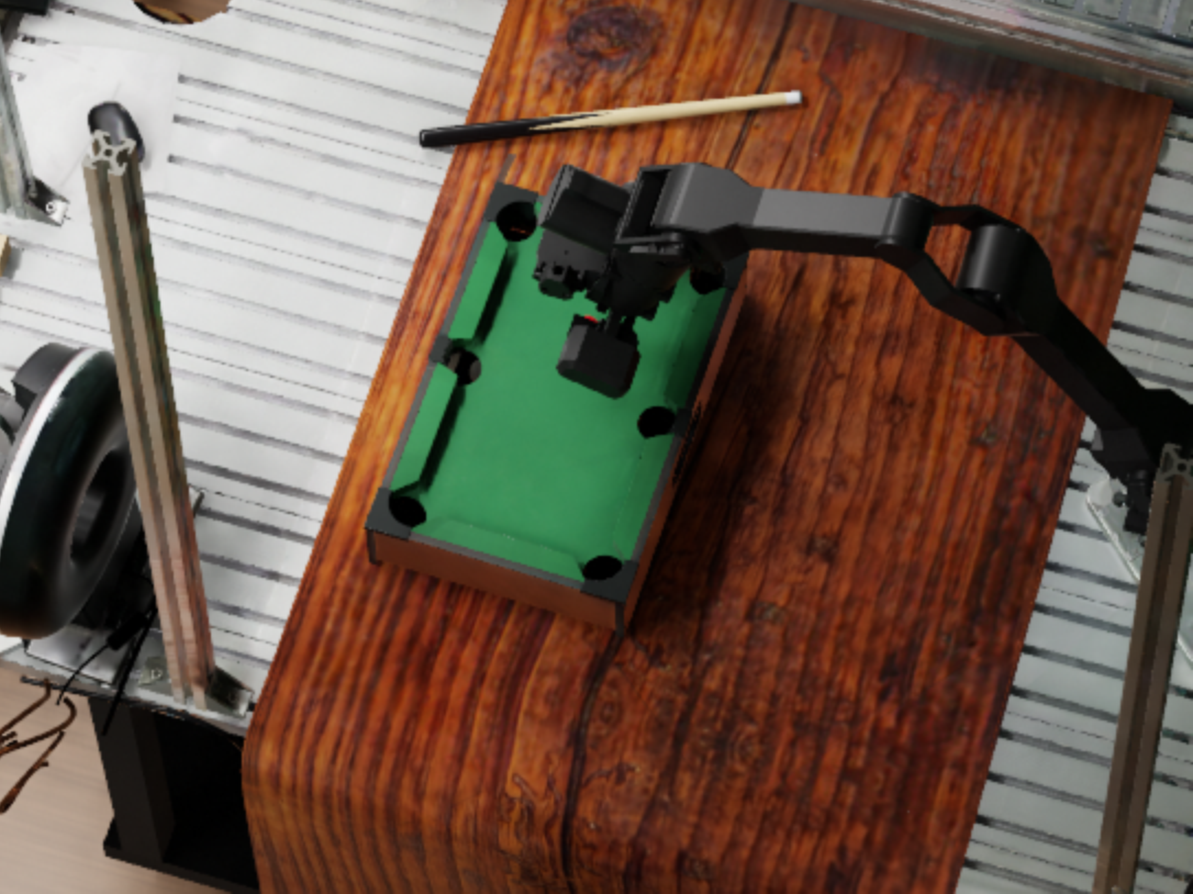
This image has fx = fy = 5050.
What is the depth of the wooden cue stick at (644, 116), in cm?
448.3
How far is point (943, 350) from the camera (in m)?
4.37
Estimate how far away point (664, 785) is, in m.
4.19
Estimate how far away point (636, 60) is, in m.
4.51
